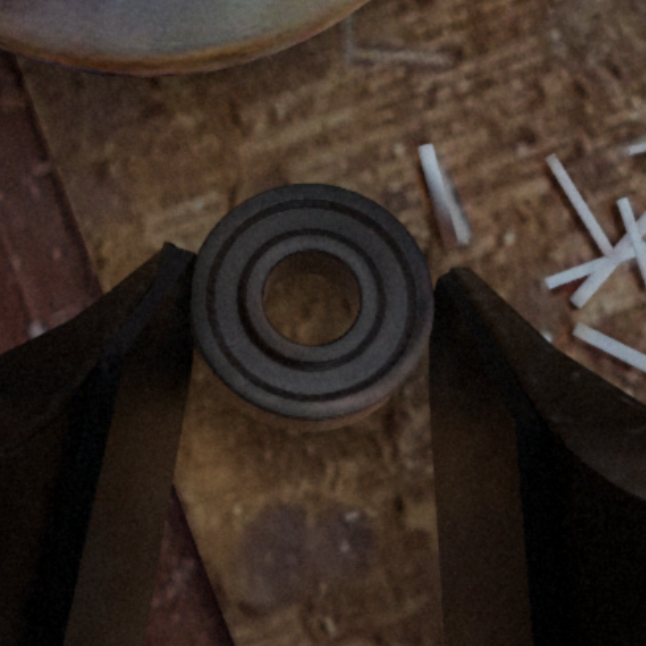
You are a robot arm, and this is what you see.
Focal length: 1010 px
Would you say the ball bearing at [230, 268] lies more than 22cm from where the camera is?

Nope.

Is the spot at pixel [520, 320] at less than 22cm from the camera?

Yep.

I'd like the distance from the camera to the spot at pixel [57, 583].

8cm.

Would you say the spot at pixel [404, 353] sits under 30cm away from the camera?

Yep.

